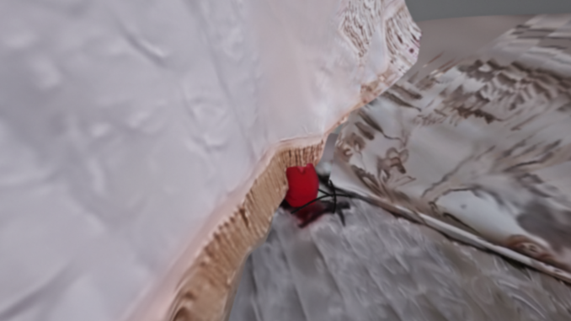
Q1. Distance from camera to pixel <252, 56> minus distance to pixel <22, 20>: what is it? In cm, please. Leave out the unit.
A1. 9.3

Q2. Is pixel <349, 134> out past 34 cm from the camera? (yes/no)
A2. No

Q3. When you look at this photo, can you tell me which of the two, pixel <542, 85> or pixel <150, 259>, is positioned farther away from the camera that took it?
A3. pixel <542, 85>

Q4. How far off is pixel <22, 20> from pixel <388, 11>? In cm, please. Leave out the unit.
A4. 32.9

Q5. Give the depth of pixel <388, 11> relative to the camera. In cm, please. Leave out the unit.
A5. 25.5

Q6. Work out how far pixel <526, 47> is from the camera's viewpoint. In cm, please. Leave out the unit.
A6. 22.7

